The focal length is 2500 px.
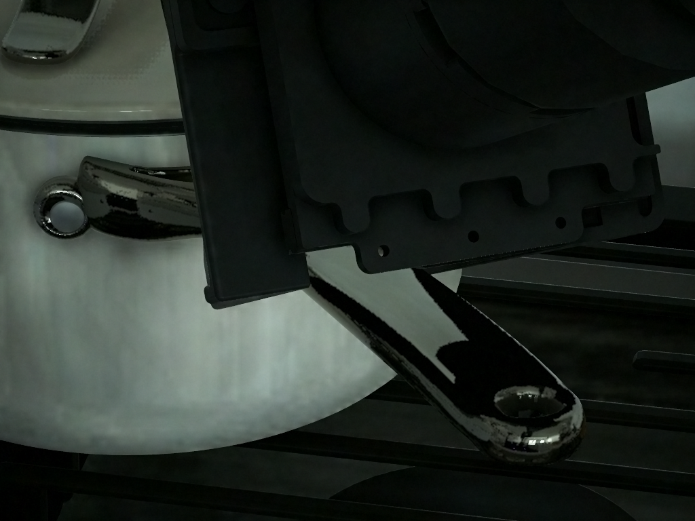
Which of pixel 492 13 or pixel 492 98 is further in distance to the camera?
pixel 492 98

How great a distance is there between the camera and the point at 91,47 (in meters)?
0.661

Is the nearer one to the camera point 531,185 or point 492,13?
point 492,13

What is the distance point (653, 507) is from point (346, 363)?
6.25 inches

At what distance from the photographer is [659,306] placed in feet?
2.598

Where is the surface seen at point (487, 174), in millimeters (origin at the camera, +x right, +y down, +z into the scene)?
(29, -18, 509)

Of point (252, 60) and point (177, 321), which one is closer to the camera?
point (252, 60)

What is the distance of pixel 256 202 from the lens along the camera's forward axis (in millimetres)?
516

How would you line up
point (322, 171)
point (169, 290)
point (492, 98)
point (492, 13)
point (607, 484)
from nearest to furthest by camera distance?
point (492, 13), point (492, 98), point (322, 171), point (169, 290), point (607, 484)

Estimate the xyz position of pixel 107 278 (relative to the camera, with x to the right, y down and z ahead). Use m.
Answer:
(-0.063, 0.005, 0.654)

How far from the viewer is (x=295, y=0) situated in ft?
1.633

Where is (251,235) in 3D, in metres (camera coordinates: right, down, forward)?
(-0.020, -0.005, 0.515)

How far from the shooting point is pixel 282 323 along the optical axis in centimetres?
67.3

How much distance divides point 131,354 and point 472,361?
0.181 meters

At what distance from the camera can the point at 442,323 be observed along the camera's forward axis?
1.717 ft

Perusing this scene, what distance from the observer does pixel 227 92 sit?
0.516 metres

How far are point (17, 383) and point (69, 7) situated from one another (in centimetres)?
10.2

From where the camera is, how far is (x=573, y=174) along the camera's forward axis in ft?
1.711

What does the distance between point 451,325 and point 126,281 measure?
0.155 m

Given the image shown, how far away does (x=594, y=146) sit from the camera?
51.8 centimetres

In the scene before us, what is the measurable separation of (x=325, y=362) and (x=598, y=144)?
186mm

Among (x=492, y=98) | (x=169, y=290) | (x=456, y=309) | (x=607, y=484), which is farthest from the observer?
(x=607, y=484)

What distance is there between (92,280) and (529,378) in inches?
7.46
